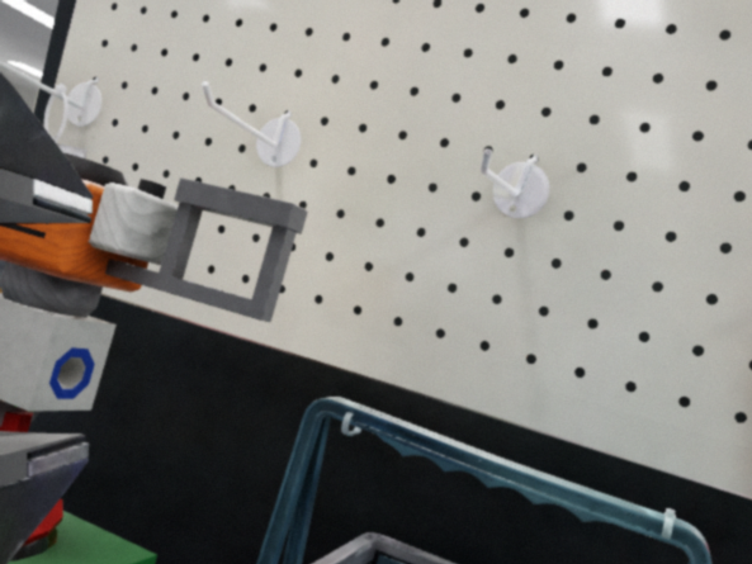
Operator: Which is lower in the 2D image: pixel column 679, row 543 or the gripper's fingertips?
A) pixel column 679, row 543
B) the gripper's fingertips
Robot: A
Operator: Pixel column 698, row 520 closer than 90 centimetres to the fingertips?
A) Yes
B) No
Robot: A
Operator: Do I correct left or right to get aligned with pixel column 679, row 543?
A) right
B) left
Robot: A
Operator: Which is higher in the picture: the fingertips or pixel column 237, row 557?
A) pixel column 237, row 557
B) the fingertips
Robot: B
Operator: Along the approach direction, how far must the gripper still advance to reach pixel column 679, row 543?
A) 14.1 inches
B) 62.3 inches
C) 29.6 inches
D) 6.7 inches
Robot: D
